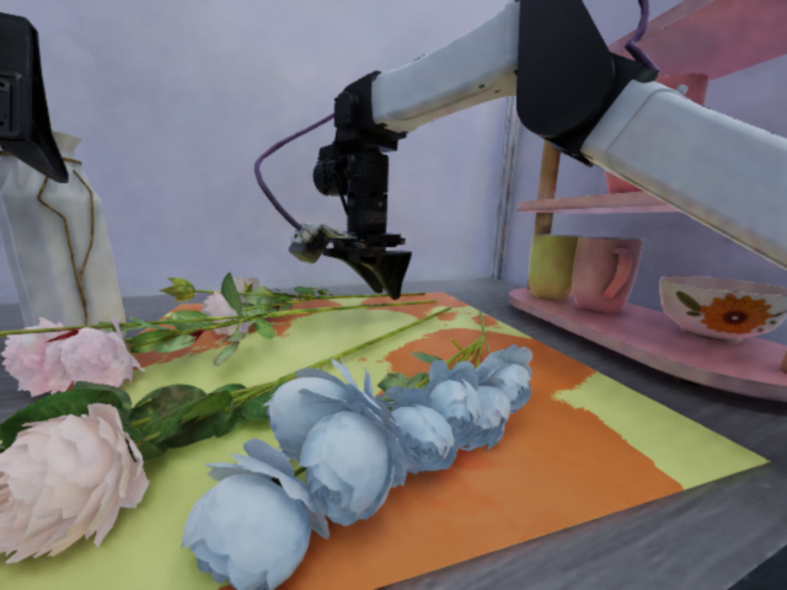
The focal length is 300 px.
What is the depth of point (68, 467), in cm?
14.2
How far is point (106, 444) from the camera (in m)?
0.158
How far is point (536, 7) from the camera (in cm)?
22.4
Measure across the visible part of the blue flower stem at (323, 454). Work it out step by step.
Physical size: about 28.0 cm
Edge pixels: (184, 545), (489, 347)
Size in pixels = sqrt((489 - 184)^2 + (545 - 347)^2) = 364 px
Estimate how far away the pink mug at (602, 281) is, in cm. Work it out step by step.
Physical size: about 11.2 cm
Edge pixels: (597, 311), (611, 237)
Size in pixels = sqrt((611 - 597)^2 + (311 - 237)^2) = 75 px
Distance from the camera = focal length * physical size / size in pixels = 300 * 11.2 / 75 = 44.8 cm
